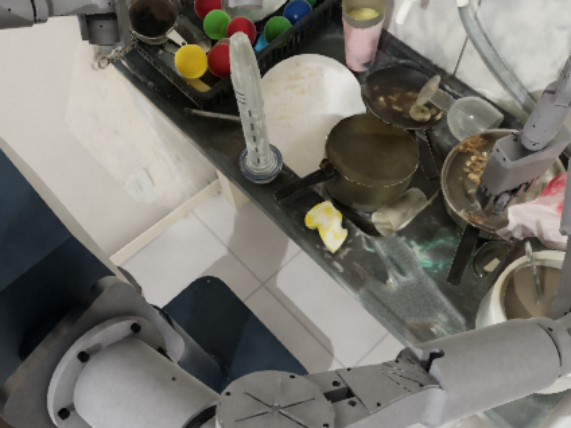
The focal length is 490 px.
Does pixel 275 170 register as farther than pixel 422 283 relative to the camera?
Yes

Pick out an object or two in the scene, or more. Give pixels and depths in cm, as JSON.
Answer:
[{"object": "small black frying pan", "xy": [397, 93], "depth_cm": 113.1}, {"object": "grey hose", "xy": [515, 89], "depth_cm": 97.4}]

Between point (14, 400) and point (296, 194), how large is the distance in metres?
0.74

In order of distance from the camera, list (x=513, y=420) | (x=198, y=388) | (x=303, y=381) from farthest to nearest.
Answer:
(x=513, y=420), (x=198, y=388), (x=303, y=381)

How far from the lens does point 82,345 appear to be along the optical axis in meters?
0.39

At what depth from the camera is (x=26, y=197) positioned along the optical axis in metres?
0.42

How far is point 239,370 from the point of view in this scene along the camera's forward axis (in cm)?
145.5

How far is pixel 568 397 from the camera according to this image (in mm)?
870

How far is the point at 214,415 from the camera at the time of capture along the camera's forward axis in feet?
1.19

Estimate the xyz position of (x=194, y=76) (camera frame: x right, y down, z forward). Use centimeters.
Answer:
(-19.7, -29.4, 108.2)

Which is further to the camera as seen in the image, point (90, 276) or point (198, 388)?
point (90, 276)

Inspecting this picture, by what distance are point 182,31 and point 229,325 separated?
2.795 feet

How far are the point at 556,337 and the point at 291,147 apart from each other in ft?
2.92

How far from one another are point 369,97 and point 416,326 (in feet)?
1.68

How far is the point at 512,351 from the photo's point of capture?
14.22 inches

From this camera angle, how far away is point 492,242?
0.82 meters

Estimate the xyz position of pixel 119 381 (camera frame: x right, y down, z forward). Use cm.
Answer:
(-13.3, 13.5, 37.8)

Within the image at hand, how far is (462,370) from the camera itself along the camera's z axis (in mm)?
338
